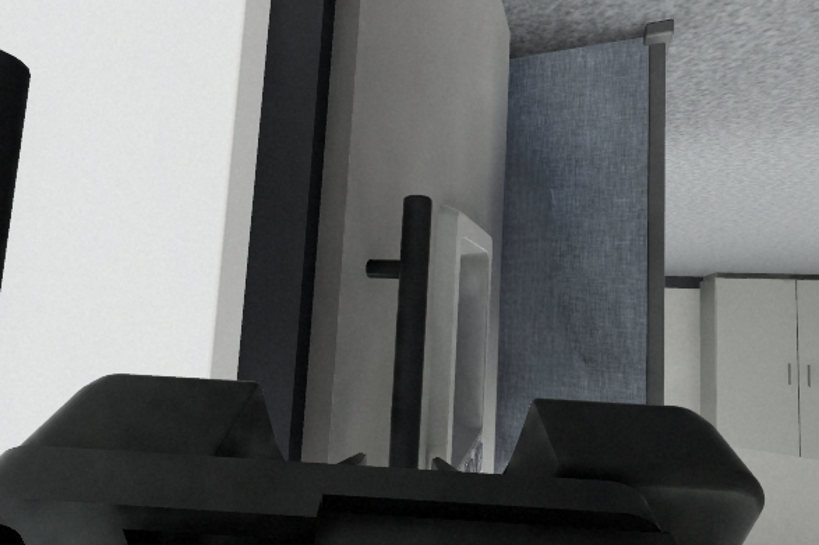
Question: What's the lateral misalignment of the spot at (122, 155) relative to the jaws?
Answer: left by 79 mm

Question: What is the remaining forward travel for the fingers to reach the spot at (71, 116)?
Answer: 7 mm

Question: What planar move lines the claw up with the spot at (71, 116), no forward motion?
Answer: left by 84 mm, up by 115 mm

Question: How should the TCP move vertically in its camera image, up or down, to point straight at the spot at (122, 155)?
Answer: up

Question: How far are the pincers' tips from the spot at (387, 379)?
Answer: 53 mm

